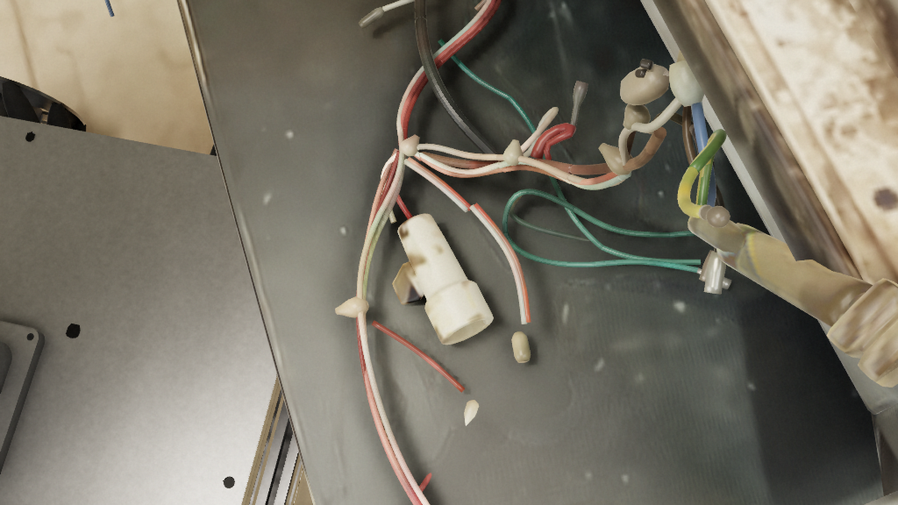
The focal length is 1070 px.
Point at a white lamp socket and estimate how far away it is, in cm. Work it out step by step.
Position in the image: (428, 261)
Edges: (398, 232), (468, 338)
Apparent span = √((468 − 398)² + (338 − 232)²) = 127 px
Actual span ≈ 4.8 cm
Distance from the camera = focal length × actual span ÷ apparent span = 1070 × 4.8 ÷ 127 = 40.4 cm
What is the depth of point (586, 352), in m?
0.398
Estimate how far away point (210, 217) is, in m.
0.949
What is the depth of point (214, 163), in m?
0.964
